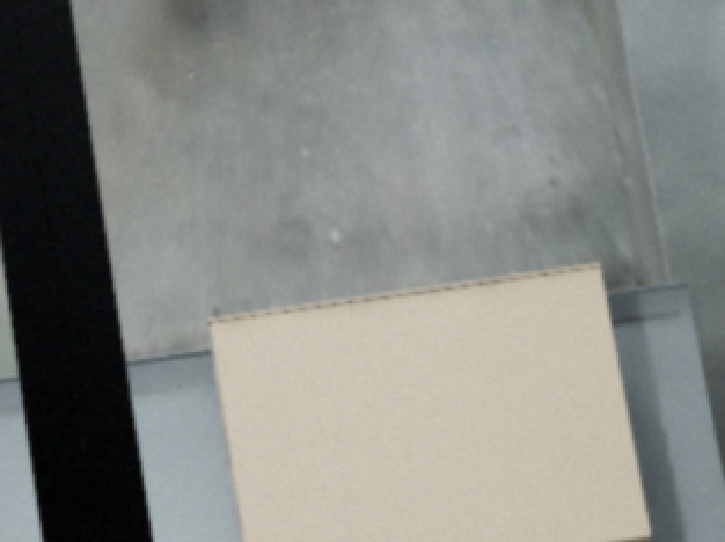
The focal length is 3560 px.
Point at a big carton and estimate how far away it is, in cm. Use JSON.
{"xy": [452, 459], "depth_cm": 424.2}
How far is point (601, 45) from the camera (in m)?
4.71
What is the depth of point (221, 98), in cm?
462.0
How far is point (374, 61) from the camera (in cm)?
466.3
